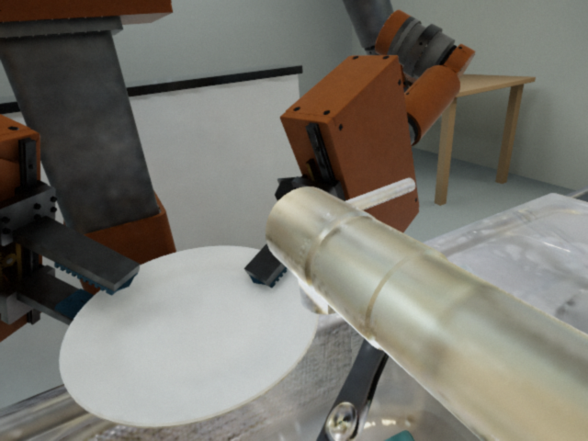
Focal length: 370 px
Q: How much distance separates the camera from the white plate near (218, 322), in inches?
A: 9.0
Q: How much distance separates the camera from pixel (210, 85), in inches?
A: 44.6
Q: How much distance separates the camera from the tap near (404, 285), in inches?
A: 2.6
